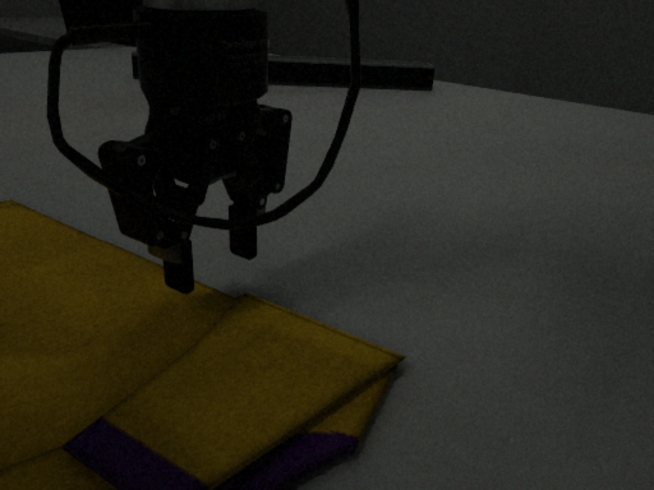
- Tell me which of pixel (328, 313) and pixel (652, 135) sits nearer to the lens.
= pixel (328, 313)
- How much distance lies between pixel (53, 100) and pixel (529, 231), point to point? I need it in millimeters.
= 433
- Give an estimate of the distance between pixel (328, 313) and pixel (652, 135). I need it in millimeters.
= 818
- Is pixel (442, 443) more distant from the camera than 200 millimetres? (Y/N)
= Y
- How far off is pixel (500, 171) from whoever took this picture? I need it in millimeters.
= 743
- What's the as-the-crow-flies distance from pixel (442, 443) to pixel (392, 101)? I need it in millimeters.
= 929
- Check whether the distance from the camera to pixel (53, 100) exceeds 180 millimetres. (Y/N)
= Y
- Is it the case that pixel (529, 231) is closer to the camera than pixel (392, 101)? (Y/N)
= Y
